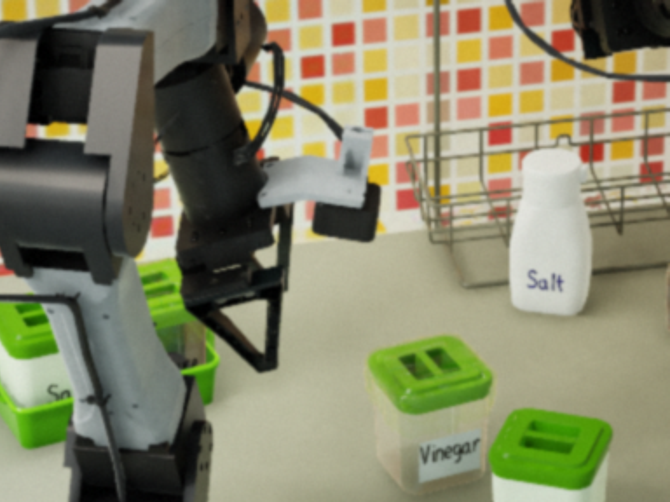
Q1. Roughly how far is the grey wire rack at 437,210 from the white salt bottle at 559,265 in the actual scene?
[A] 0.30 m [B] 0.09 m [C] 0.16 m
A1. C

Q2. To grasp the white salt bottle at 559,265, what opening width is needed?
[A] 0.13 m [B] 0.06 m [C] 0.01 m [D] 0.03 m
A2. B

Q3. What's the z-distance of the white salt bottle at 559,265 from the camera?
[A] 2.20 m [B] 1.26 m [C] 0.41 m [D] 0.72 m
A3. A

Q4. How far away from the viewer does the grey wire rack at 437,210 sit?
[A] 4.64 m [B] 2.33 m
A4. B

